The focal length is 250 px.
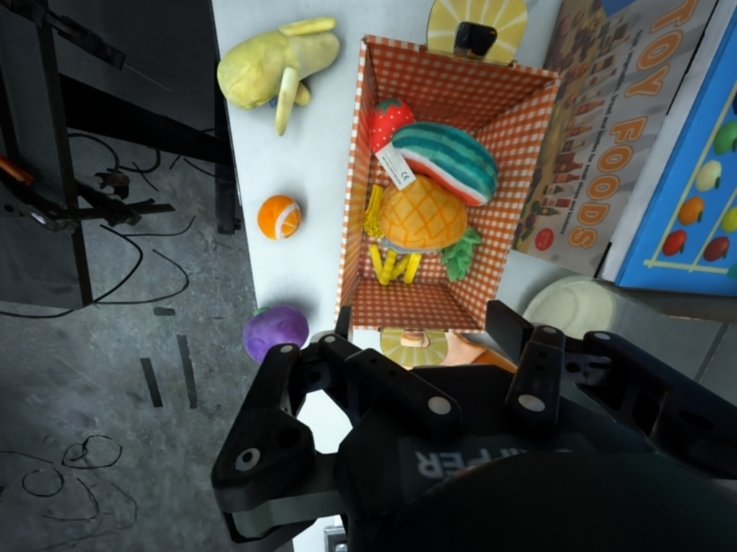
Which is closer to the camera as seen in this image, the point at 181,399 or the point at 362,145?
the point at 362,145

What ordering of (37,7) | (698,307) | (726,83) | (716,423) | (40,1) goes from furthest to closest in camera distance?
(40,1), (37,7), (698,307), (726,83), (716,423)

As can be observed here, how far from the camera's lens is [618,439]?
0.064 m

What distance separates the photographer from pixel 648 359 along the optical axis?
0.295ft

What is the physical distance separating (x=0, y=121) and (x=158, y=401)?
5.372ft

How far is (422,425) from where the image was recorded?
0.220ft

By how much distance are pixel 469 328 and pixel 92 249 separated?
163.5 centimetres

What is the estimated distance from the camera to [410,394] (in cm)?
7.3

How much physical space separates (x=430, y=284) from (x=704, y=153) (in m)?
0.263

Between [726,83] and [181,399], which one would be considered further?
[181,399]

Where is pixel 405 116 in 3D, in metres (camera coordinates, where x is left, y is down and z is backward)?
(-0.039, -0.167, -0.260)

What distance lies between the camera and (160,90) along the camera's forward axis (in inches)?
38.26

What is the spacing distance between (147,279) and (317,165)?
1356 millimetres

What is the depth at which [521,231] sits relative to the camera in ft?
1.014

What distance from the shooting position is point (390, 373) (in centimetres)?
8.3

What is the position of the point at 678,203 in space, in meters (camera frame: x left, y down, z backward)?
(-0.230, -0.054, -0.184)

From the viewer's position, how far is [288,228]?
0.976ft

